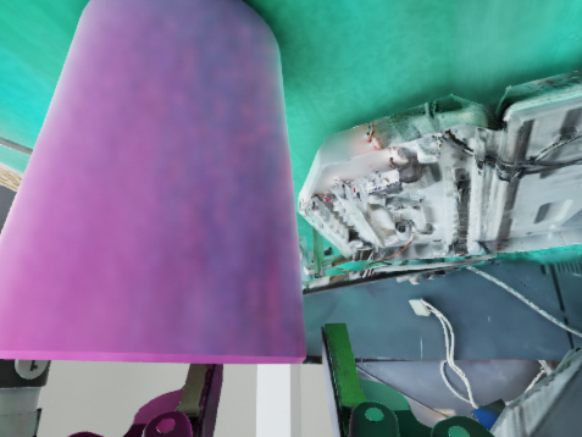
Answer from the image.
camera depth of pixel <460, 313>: 525 mm
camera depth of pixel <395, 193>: 272 mm
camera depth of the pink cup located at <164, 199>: 112 mm
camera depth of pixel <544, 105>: 204 mm
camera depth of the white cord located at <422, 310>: 543 mm
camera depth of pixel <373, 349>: 579 mm
